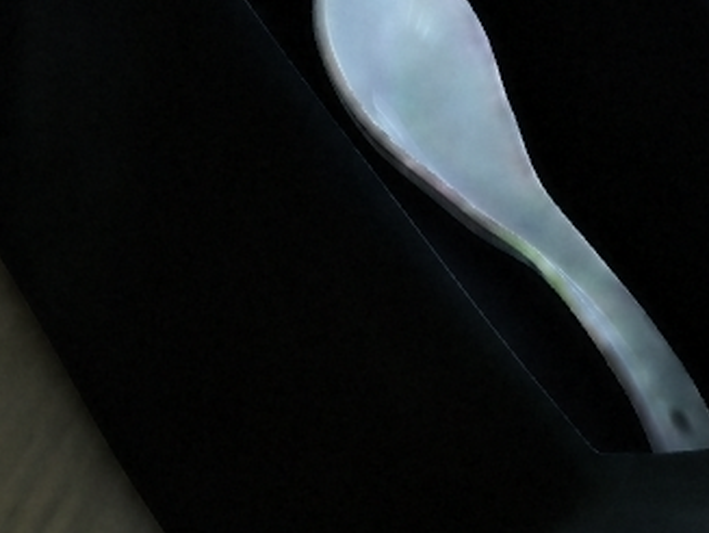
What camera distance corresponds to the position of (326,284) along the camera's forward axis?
18.9cm

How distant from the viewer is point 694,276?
0.306m

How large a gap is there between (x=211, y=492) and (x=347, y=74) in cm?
12.3

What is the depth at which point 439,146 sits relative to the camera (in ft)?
1.022

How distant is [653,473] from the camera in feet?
0.561

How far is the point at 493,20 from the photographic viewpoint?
340mm

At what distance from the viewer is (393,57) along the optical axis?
318 millimetres

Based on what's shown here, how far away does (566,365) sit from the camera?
0.292 m

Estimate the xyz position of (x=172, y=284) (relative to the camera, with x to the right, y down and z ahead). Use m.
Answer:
(-0.025, 0.003, 0.211)

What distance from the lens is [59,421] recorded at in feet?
0.736

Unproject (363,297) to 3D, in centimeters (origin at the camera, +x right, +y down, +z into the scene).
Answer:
(0.1, 0.4, 18.4)

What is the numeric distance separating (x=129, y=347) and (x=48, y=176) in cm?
3.1
